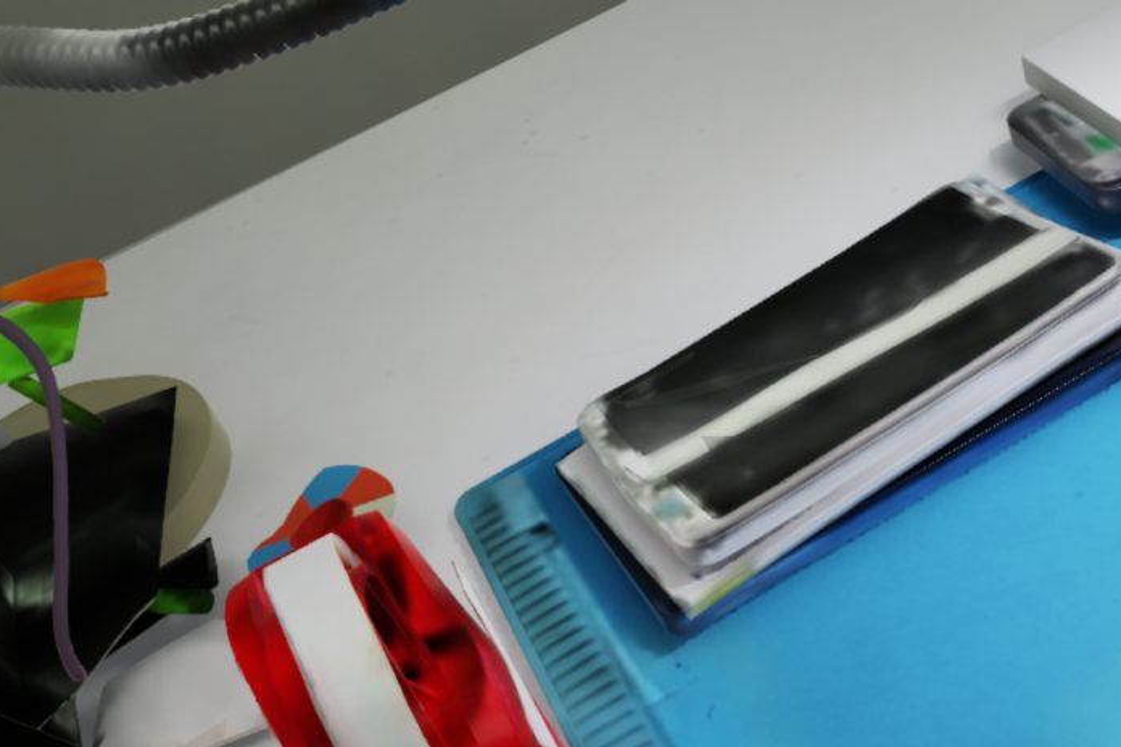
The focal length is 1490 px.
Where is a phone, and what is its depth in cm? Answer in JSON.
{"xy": [817, 380], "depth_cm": 44.2}
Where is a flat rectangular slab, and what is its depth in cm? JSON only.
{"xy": [678, 581], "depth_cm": 41.7}
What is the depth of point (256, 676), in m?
0.33
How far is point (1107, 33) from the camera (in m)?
0.51
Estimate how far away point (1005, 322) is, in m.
0.43
